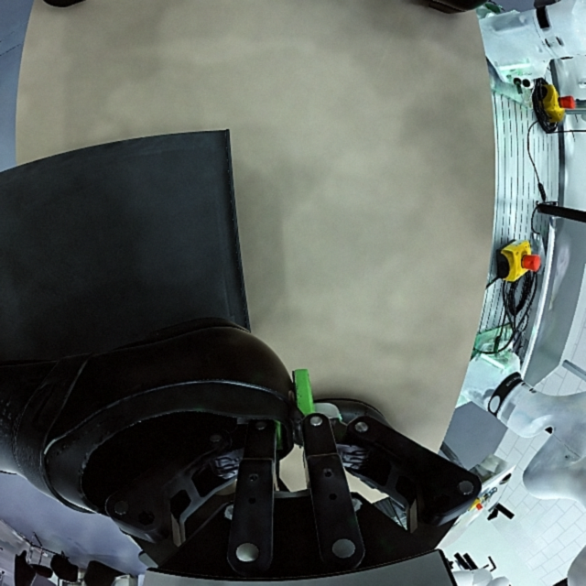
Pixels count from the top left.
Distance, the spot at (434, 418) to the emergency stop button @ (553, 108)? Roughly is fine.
I get 81cm.

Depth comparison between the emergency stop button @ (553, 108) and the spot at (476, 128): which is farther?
My answer is the emergency stop button @ (553, 108).

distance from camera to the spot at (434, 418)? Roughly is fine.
I'd estimate 47cm.

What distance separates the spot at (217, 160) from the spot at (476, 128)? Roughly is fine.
They're about 35cm apart.

